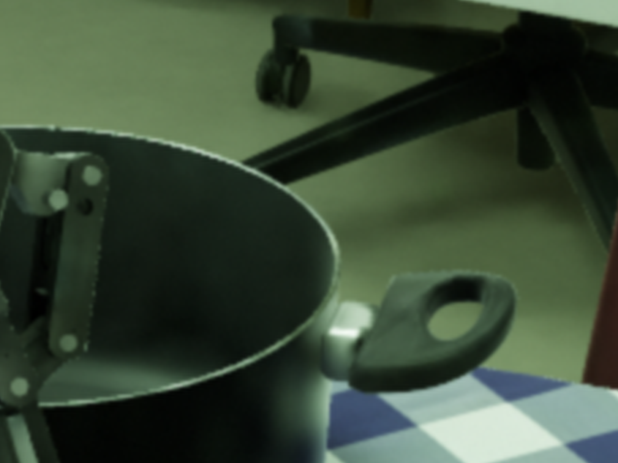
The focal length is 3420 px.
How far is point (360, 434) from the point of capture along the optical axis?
139.1cm

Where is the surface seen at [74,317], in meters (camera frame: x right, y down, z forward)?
(-0.066, 0.024, 0.967)

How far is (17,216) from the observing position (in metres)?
1.411

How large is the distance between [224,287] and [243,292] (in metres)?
0.011

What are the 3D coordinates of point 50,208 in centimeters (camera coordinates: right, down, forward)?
(-7.3, -0.7, 96.7)

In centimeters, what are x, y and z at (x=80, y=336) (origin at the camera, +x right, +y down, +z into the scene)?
(-6.5, 3.0, 96.8)

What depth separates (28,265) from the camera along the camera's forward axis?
4.656 feet

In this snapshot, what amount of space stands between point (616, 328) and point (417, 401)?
0.562 m

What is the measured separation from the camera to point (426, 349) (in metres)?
1.231

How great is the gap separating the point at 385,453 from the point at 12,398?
1.422 feet

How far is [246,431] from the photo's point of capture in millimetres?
1226

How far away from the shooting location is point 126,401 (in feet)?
3.894

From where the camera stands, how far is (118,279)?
141.6cm

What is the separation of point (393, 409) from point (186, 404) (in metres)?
0.226

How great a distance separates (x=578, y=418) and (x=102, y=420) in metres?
0.289

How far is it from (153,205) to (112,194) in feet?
0.060

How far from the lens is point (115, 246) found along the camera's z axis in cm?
141.1

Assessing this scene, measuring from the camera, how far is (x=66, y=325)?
966 mm
